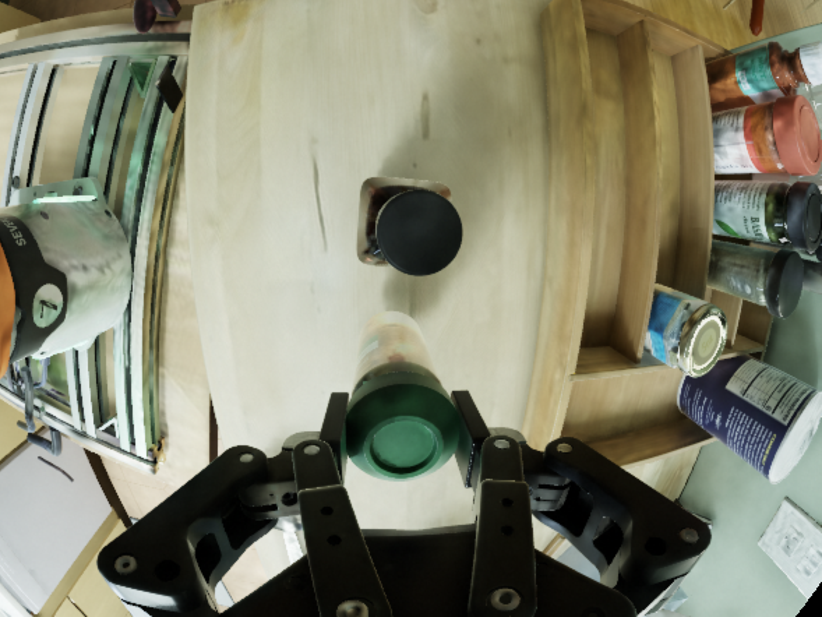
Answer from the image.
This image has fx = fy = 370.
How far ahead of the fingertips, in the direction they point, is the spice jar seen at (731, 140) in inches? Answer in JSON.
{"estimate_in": 1.9}

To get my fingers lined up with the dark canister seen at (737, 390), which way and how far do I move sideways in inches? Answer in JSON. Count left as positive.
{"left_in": -11.5}

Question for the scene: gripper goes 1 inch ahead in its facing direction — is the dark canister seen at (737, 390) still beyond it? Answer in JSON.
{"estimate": true}

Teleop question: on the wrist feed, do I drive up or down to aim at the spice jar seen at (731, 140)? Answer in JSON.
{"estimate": "up"}

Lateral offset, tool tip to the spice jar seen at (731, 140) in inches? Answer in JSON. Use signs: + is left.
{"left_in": -10.0}

